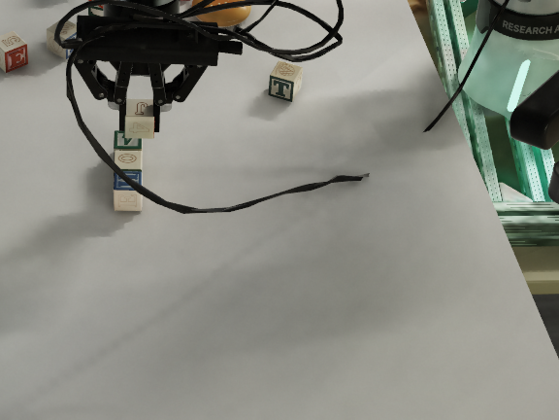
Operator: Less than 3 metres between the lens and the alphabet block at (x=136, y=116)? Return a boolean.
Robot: true
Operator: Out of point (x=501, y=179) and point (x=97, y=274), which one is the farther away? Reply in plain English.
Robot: As for point (x=501, y=179) and point (x=97, y=274), the farther away is point (x=501, y=179).
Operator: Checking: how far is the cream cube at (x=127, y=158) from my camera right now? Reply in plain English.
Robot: Seen from the camera, the cream cube at (x=127, y=158) lies at a depth of 1.69 metres.
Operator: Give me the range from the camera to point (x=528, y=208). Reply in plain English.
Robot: The estimated depth of point (x=528, y=208) from the camera is 1.84 metres.
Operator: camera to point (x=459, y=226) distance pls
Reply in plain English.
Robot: The camera is separated from point (x=459, y=226) by 1.69 metres.
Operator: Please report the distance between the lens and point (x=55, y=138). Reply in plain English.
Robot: The camera sees point (x=55, y=138) at a depth of 1.75 metres.
